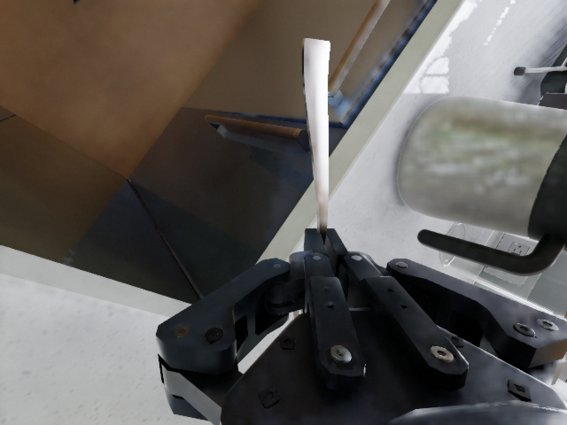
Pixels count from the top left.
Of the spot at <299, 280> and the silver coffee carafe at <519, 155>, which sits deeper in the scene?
It would be the silver coffee carafe at <519, 155>.
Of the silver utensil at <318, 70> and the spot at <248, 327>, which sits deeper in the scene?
It would be the silver utensil at <318, 70>.
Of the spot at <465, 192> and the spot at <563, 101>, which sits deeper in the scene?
It would be the spot at <563, 101>.
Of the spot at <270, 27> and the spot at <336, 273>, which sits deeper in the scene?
It would be the spot at <270, 27>.
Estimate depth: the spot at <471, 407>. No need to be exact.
Its depth is about 4 cm.
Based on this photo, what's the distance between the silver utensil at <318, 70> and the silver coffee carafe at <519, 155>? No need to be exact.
Close to 23 cm.
